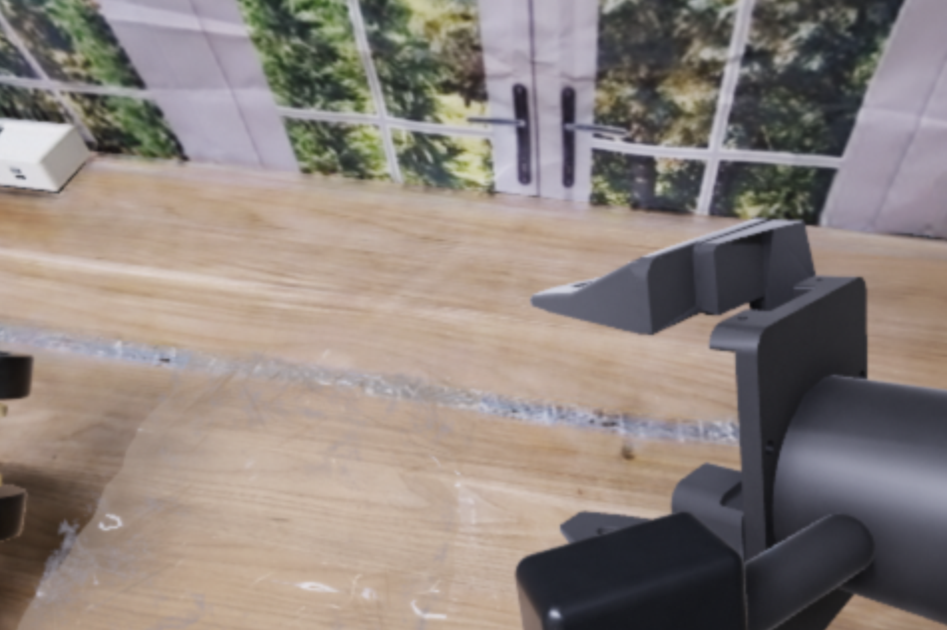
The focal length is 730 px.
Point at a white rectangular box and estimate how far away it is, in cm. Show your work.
Location: (64, 152)
Opposite edges: (9, 186), (16, 119)
Apparent size = √((16 - 9)² + (186 - 119)²) = 67 px
True size ≈ 8.1 cm
Distance from the camera = focal length · true size / apparent size = 730 · 8.1 / 67 = 88.3 cm
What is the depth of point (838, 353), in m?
0.206
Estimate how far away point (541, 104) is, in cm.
69.3
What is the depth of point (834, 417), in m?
0.184
